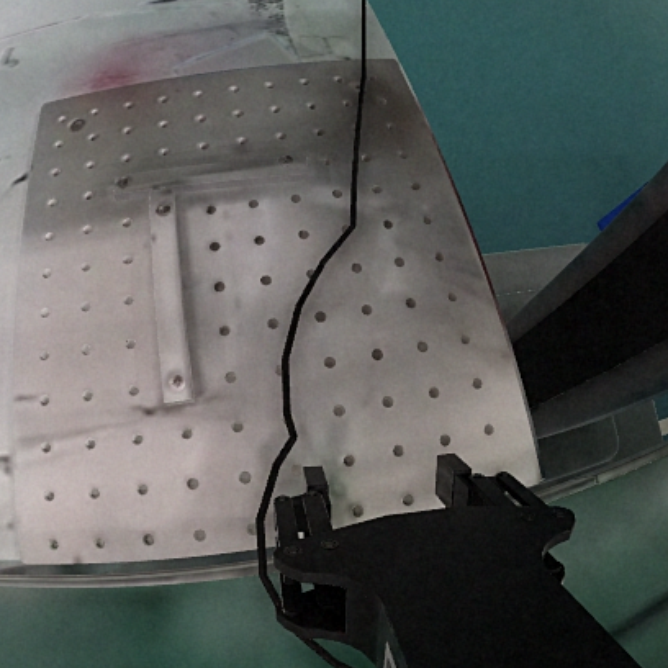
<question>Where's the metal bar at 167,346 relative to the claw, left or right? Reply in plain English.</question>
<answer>For the metal bar, it's left.</answer>
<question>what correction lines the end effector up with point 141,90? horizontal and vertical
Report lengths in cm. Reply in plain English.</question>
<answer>Jog 13.6 cm to the left and 21.9 cm up.</answer>
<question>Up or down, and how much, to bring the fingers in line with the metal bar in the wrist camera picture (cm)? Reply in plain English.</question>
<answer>4.9 cm up.</answer>
